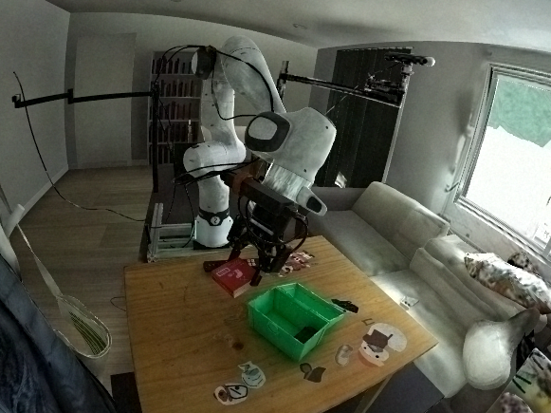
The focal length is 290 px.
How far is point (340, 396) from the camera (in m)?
0.44
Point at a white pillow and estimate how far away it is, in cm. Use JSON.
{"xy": [481, 360], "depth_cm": 99.7}
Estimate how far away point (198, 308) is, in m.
0.57
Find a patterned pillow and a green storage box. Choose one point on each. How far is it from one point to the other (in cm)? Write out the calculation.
Patterned pillow: at (497, 270), depth ≈ 131.3 cm
Green storage box: at (290, 318), depth ≈ 57.9 cm
Difference across the image ≈ 107.1 cm
Depth difference = 131.3 - 57.9 = 73.4 cm
Distance = √(difference across the image² + depth difference²) = √(107.1² + 73.4²) = 129.8 cm
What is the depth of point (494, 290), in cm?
127.9
